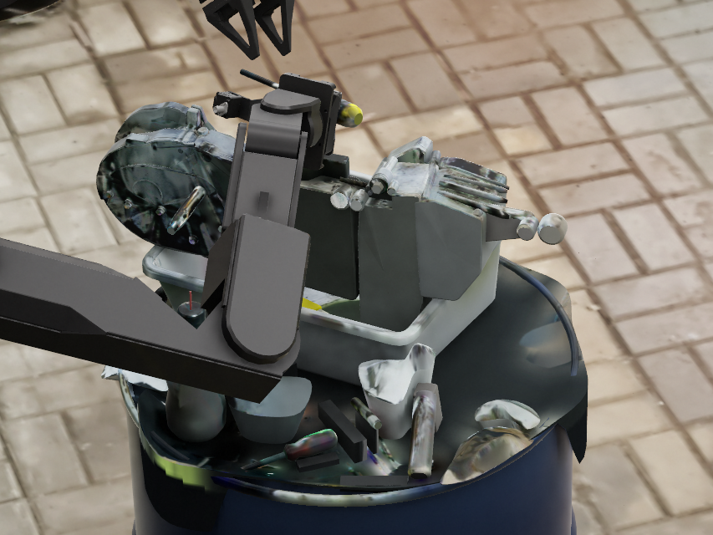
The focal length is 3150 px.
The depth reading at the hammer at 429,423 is three hundred sixty-five centimetres.
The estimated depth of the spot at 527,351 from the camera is three hundred eighty-five centimetres.
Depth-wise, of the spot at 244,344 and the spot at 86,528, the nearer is the spot at 244,344.
